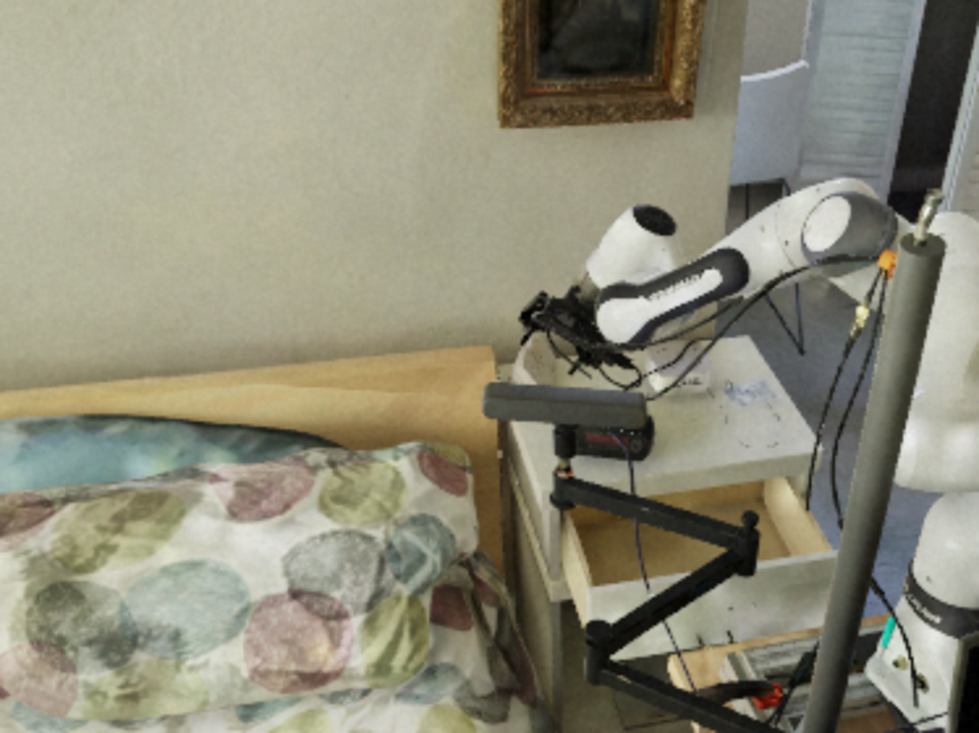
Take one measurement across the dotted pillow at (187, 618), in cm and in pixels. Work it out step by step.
Real size ≈ 35.4 cm
Edges: (167, 471), (200, 711)
Size in pixels = sqrt((200 - 167)^2 + (711 - 471)^2) = 242 px
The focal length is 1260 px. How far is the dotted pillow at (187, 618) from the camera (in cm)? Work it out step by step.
Distance from the camera = focal length * real size / size in pixels = 1260 * 35.4 / 242 = 184.3 cm
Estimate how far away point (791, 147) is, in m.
3.145
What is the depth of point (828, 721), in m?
1.127
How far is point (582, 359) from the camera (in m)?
2.021
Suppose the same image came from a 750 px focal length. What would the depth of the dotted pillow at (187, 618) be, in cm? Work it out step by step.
Distance from the camera = focal length * real size / size in pixels = 750 * 35.4 / 242 = 109.7 cm
